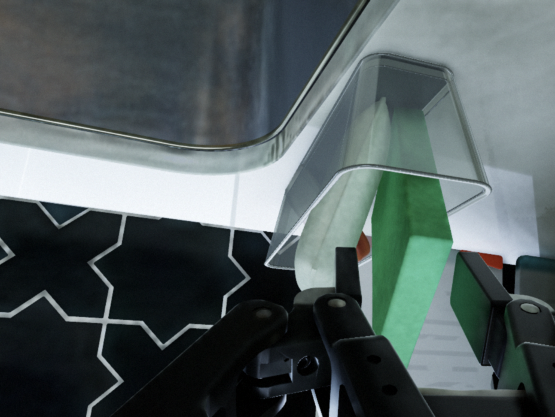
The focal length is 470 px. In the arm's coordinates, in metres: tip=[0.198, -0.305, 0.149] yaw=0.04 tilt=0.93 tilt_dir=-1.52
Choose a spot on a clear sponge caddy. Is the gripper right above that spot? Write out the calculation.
Clear sponge caddy: pixel (413, 121)
Going straight down, the gripper lands at: (401, 23)
Offset right in the image ≈ 0.007 m
Offset up in the image ≈ -0.014 m
Image right, in the arm's axes = (cos(yaw), sin(yaw)) = (cos(0.04), sin(0.04)) = (0.999, 0.040)
Image up, in the arm's axes = (-sin(yaw), cos(yaw)) = (-0.040, 0.999)
Move = offset right × image right + offset up × image up = 0.007 × (0.999, 0.040) + (-0.014) × (-0.040, 0.999) = (0.008, -0.014) m
New position = tip + move = (0.198, -0.305) + (0.008, -0.014) = (0.206, -0.319) m
Distance to move = √(0.008² + (-0.014)²) = 0.016 m
Lined up (within 0.02 m)? 0.016 < 0.02, so yes
